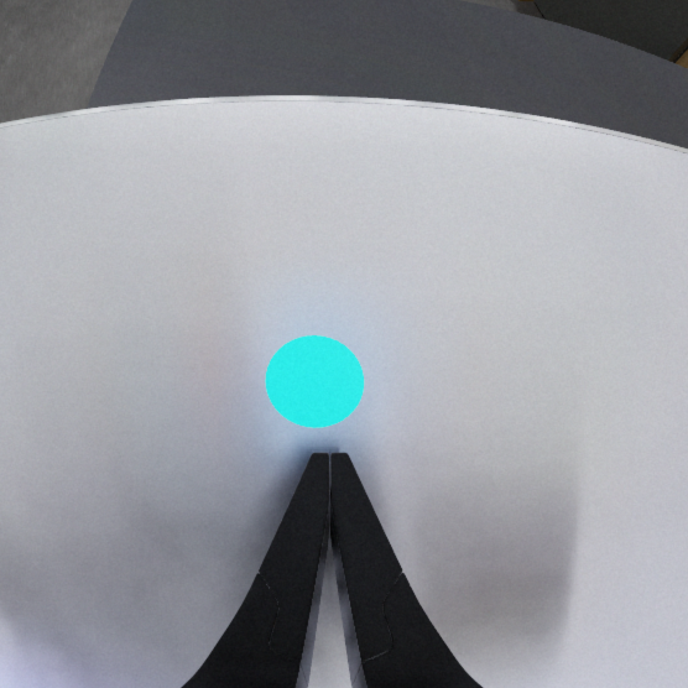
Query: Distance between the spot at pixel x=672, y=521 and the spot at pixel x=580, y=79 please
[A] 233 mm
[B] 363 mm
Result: [B]
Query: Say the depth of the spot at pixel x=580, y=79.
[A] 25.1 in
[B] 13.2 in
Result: [B]
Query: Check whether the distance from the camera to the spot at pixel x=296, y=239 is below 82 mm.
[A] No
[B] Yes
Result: [A]
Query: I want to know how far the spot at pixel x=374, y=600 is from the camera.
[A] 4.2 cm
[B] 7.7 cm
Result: [B]
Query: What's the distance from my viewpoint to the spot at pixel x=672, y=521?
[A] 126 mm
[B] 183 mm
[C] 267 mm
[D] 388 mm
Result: [A]
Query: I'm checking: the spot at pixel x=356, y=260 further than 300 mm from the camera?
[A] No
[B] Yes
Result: [A]
